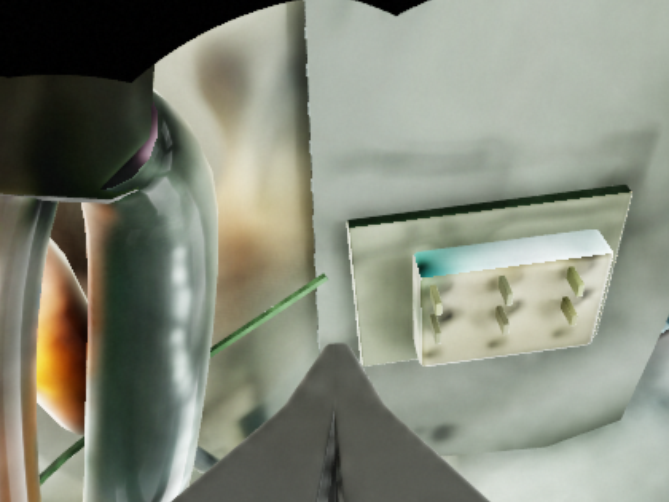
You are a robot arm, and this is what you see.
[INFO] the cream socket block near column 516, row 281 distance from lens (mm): 155
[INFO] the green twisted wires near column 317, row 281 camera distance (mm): 152
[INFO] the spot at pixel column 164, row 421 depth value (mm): 133
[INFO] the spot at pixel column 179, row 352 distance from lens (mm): 128
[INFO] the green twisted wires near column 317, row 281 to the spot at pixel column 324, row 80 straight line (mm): 48
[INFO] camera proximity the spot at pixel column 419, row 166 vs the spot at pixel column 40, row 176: spot at pixel column 40, row 176
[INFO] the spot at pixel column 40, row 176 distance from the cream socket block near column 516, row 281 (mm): 110
